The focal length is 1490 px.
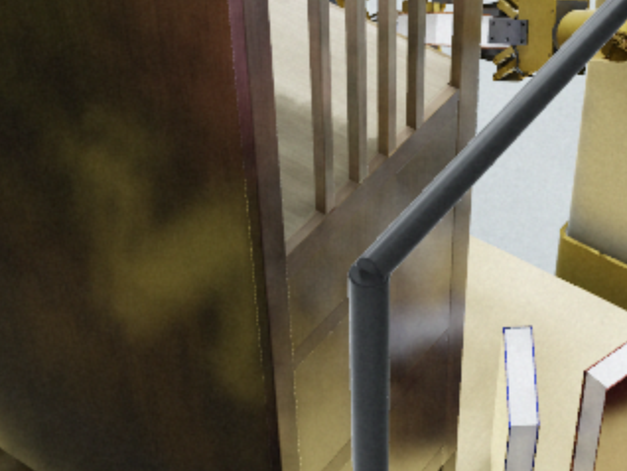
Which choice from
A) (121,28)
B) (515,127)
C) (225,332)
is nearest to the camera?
(515,127)

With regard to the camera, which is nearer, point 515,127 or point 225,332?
point 515,127

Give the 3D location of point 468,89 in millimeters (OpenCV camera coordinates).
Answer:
(158, -149, 1511)

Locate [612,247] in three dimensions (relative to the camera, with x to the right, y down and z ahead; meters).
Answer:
(0.458, 0.018, 2.267)

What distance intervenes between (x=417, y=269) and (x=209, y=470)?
0.315 m

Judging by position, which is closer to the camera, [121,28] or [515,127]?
[515,127]

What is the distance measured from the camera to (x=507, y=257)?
230.6 centimetres

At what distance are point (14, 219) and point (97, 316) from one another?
13.2cm

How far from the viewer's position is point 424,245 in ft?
5.217

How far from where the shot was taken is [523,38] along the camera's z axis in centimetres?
157.4

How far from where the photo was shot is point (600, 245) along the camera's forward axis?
2281 millimetres

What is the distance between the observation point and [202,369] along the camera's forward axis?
1.503 m

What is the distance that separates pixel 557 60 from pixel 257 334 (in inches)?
29.83

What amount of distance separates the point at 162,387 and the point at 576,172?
882mm

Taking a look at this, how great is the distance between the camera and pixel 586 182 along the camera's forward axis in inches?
87.27

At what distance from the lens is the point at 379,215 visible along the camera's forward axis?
4.804ft

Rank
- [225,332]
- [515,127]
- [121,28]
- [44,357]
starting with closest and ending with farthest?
1. [515,127]
2. [121,28]
3. [225,332]
4. [44,357]

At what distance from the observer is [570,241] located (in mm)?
2305

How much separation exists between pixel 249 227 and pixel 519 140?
2.391 m

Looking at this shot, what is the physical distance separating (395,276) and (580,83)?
90.70 inches

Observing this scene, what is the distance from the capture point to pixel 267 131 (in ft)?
3.985

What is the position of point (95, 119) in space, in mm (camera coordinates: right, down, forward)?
(-194, -104, 1342)
